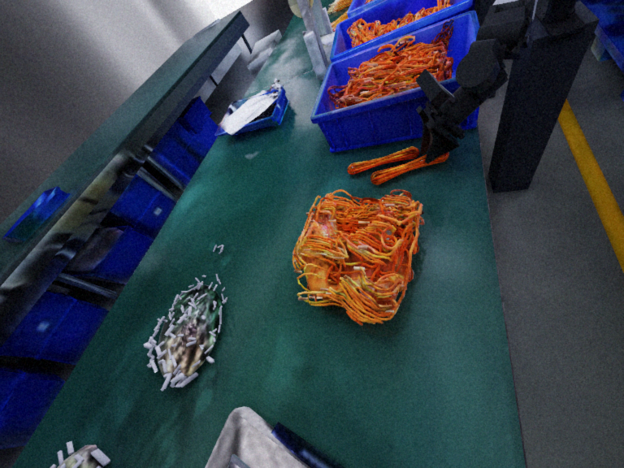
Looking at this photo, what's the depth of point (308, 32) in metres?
1.000 m, roughly.
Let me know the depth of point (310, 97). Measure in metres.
Depth: 1.100 m.
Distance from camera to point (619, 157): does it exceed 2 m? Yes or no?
No
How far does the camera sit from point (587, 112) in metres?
Looks like 1.281 m.
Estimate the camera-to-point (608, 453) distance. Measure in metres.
Looks like 0.705 m.
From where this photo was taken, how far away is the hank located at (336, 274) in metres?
Depth: 0.511 m.
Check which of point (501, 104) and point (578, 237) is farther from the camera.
Probably point (501, 104).
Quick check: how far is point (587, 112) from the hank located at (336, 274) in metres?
The distance is about 1.768 m.
